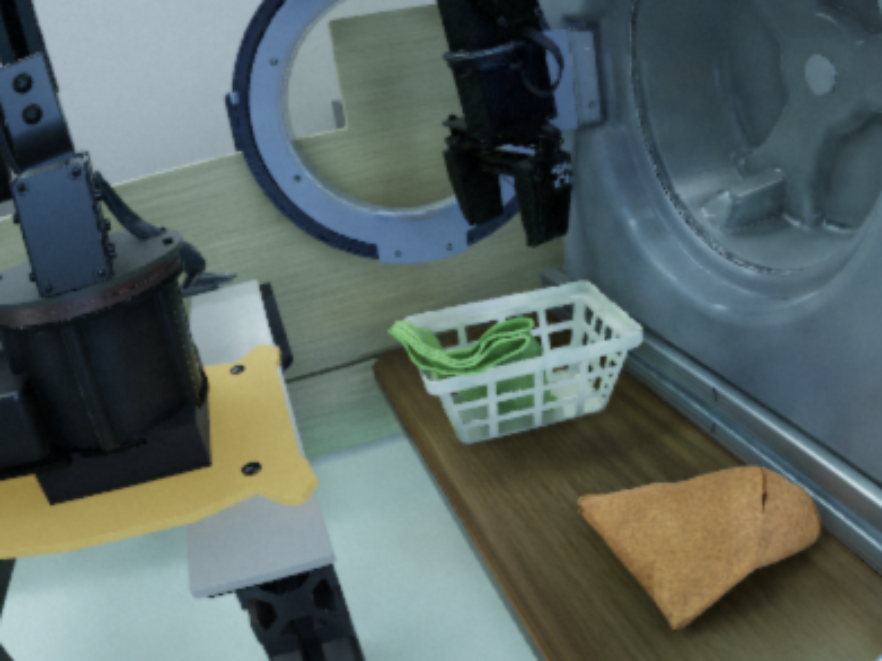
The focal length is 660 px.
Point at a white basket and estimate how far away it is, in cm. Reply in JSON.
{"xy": [465, 425], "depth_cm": 42.2}
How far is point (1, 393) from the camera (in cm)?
24.3
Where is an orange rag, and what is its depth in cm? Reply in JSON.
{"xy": [759, 513], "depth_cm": 27.7}
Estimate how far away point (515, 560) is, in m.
0.330
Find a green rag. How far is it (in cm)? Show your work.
Position in the image: (416, 339)
Opposite edges: (406, 351), (541, 348)
Span in pixels = √((541 − 406)² + (351 − 348)²) = 135 px
Actual span ≈ 8.2 cm
Distance = focal length × actual span / span in pixels = 660 × 8.2 / 135 = 40.1 cm
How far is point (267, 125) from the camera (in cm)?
47.4
